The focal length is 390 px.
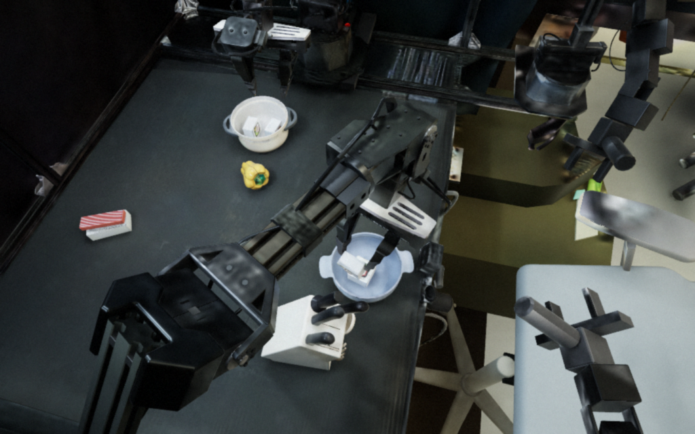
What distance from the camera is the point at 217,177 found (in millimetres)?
806

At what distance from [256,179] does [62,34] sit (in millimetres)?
457

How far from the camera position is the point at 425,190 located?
785 mm

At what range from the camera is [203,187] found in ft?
2.603

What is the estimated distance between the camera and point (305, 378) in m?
0.610

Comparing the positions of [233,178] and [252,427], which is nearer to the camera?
[252,427]

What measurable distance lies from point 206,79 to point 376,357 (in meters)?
0.755

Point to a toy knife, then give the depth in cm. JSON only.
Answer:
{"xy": [313, 339], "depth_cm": 48.5}

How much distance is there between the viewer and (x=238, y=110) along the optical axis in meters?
0.831

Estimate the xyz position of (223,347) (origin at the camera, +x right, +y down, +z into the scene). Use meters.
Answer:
(-0.090, 0.095, 0.287)

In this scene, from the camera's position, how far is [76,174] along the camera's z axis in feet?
2.671

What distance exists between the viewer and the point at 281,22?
3.406 feet

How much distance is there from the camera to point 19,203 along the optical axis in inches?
28.66

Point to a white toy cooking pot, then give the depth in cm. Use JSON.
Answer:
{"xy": [271, 109], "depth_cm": 86.4}

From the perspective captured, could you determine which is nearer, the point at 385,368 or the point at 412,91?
the point at 385,368

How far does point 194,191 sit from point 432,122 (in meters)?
0.540

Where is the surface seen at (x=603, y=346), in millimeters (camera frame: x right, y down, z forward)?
(284, 143, 436)

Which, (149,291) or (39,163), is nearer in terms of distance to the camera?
(149,291)

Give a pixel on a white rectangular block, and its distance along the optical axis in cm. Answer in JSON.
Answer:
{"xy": [359, 266], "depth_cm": 57.6}

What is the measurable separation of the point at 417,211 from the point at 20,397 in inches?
25.88
